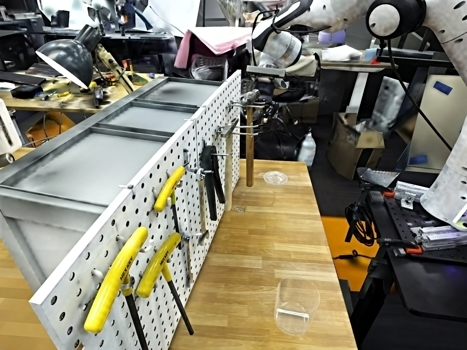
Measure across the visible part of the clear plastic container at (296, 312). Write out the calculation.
Actual span ≈ 8.7 cm
Opposite edges: (275, 303), (317, 309)
Apparent span = √((317 − 275)² + (309 − 303)²) = 42 px
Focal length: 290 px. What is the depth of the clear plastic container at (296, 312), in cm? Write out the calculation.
Depth = focal length × actual span ÷ apparent span = 290 × 8.7 ÷ 42 = 60.1 cm
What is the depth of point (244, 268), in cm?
76.3
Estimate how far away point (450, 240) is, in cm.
75.8
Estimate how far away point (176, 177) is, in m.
0.47
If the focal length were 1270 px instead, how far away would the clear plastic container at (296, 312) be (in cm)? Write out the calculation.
Depth = focal length × actual span ÷ apparent span = 1270 × 8.7 ÷ 42 = 263.1 cm
